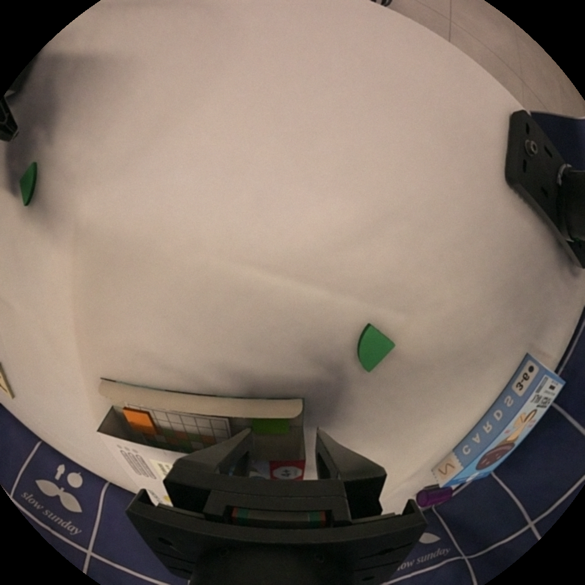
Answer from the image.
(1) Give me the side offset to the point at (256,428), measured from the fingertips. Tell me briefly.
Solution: Estimate: 21 mm left.
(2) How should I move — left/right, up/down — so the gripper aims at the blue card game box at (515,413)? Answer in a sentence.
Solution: Move the gripper 237 mm right and 28 mm down.
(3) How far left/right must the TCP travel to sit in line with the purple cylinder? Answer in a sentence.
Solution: It's 230 mm right.
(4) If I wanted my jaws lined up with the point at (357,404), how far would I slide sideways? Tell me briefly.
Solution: About 54 mm right.
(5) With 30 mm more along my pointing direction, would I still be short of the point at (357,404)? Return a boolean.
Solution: False
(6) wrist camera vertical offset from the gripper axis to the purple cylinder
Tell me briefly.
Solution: Looks like 207 mm down.
